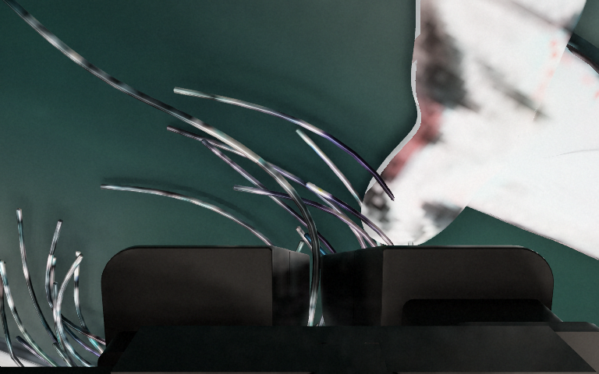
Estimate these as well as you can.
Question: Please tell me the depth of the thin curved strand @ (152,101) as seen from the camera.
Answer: 13.2 centimeters.

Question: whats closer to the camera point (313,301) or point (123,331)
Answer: Point (123,331).

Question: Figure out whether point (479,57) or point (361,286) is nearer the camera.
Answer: Point (361,286).

